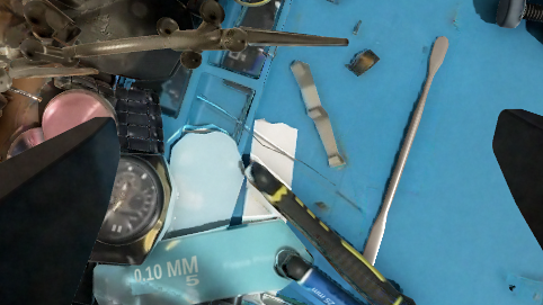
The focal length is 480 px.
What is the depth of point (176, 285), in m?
0.27
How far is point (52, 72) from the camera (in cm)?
23.1
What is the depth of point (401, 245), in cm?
26.9
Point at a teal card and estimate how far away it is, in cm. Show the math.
Position in the image: (199, 254)
Opposite edges: (92, 284), (307, 249)
Size in the image = sqrt((307 - 92)**2 + (284 - 249)**2) = 218 px
Actual size ~ 12.2 cm
Depth = focal length * actual size / size in the image = 480 * 12.2 / 218 = 26.9 cm
